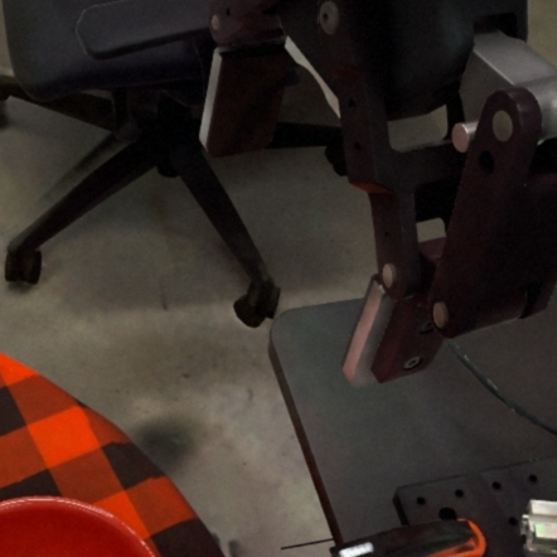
[request] 4 m — is the point at (132,137) closer than that to the camera? (Y/N)
[reply] Y
[request] The point at (391,287) or the point at (250,450), which one's closer?
[reply] the point at (391,287)
[request] In this picture, how far from the camera is the point at (245,129)? (in m)
[reply] 0.32 m
[request] Need depth of the point at (135,170) from the camera. (in m)
[reply] 1.88 m
